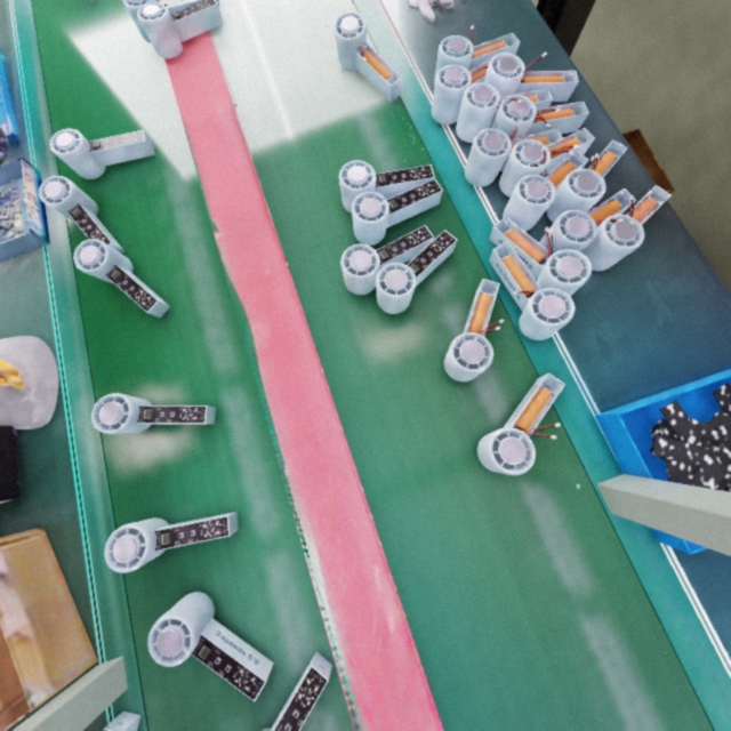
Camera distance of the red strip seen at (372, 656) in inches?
Around 16.5 inches.

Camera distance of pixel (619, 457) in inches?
Around 17.3 inches.

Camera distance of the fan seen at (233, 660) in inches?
Around 16.0 inches.

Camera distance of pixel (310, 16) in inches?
Around 26.4 inches.

